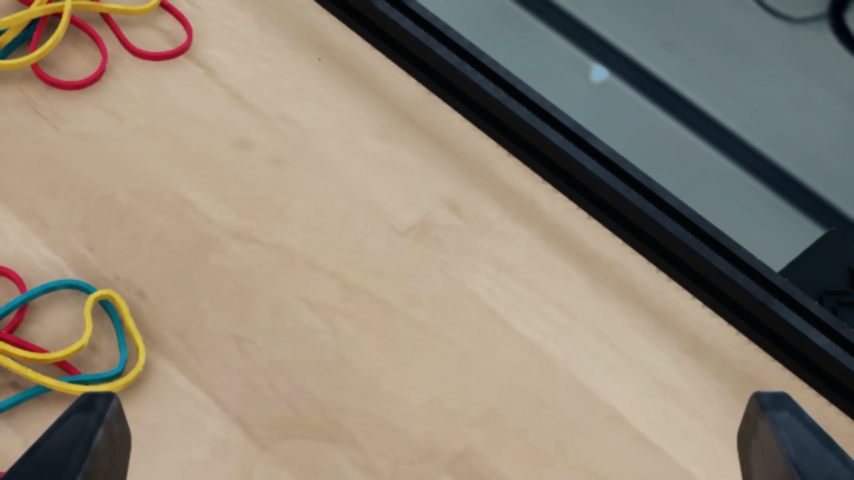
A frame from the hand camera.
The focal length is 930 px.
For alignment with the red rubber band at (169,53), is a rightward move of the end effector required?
no
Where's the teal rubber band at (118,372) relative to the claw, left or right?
left
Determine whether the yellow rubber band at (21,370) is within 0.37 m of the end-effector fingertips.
yes
